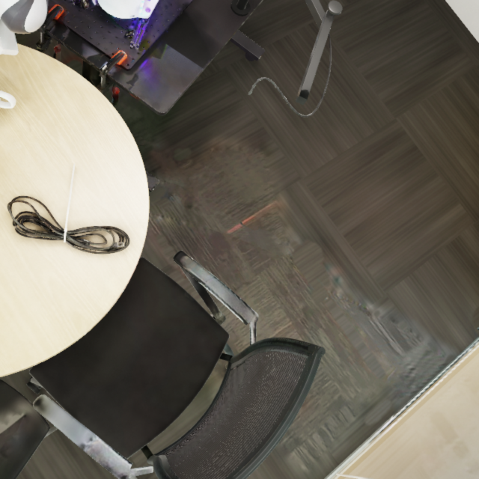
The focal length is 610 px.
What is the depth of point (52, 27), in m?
1.697
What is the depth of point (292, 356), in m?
1.484
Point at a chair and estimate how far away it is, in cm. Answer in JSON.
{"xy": [144, 340], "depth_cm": 175.6}
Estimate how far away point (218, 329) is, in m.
1.821
